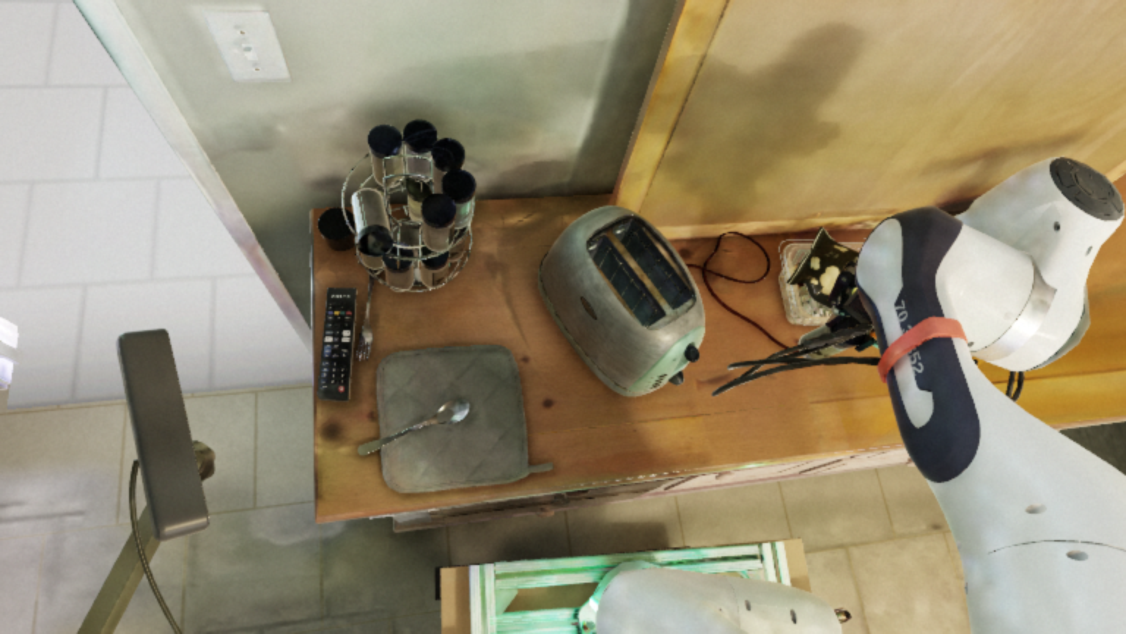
What's the minimum gripper opening that fits around the silver toaster seen at (595, 298), in mm? 214 millimeters
Camera-wise, the wire spice rack seen at (403, 231) or the silver toaster seen at (595, 298), which is closer? the silver toaster
I'm wondering how far the silver toaster seen at (595, 298) is from the black remote control seen at (339, 320). In mm, please. 388 millimeters
Along the viewing direction, how far away is the black remote control, in mm? 997 millimeters
